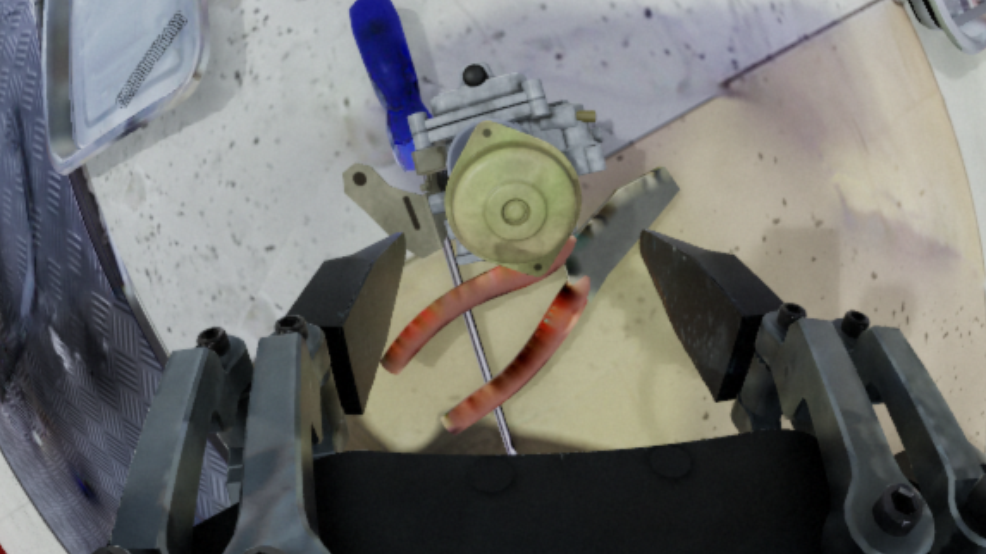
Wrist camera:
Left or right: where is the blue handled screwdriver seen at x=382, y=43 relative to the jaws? Left.
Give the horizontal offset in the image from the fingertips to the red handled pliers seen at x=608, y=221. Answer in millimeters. Right 51 mm.
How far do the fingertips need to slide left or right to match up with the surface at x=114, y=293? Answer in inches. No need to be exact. Left 13 in.
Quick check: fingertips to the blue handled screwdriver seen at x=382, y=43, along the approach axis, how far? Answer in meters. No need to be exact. About 0.11 m.
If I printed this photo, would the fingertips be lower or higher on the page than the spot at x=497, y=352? Higher.
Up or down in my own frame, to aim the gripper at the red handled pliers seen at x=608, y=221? Down.
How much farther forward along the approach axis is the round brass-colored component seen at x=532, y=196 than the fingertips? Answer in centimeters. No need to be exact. About 3 cm.
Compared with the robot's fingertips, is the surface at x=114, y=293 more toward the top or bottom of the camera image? Bottom.
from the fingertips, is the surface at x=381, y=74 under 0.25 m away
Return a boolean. True
